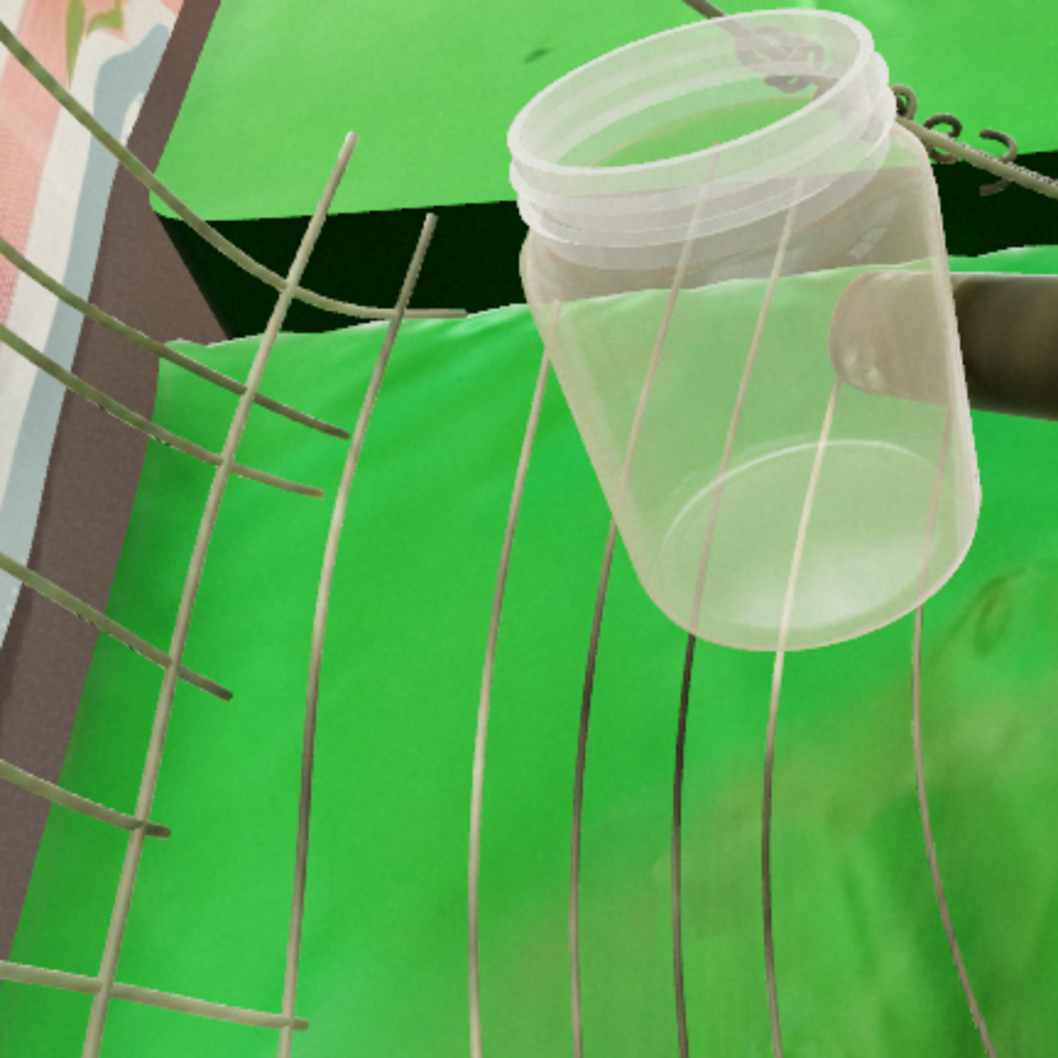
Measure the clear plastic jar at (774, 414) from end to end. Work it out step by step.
Actual size ≈ 8.6 cm
Edge pixels: (677, 27), (832, 643)
Size in pixels = sqrt((832 - 677)^2 + (643 - 27)^2) = 635 px
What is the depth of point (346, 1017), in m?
0.236
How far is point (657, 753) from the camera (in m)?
0.263
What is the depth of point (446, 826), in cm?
25.7
